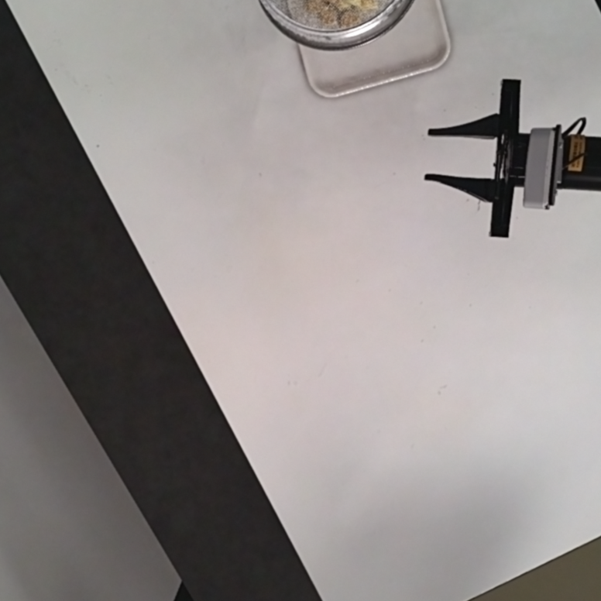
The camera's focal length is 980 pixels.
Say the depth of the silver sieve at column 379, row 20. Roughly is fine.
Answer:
1.1 metres
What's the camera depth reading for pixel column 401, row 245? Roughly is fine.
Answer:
1.3 metres
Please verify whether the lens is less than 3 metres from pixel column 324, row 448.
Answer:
yep
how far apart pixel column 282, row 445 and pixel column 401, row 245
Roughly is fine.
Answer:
0.3 metres
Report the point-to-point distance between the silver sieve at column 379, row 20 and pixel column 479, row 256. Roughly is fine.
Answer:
0.4 metres
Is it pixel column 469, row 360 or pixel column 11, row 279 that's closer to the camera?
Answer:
pixel column 469, row 360
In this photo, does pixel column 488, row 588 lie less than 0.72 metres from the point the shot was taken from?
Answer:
nope
